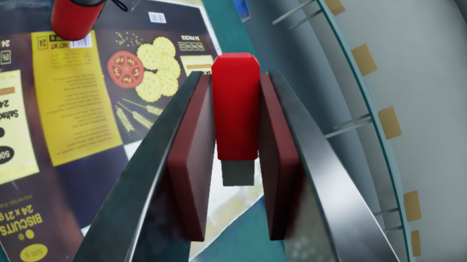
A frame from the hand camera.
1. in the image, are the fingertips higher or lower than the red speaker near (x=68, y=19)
lower
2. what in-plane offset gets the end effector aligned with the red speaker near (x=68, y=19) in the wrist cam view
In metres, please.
left: 0.232m; up: 0.034m
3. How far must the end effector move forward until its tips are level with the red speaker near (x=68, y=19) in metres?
0.210m
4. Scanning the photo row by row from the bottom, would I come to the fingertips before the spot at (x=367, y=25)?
yes
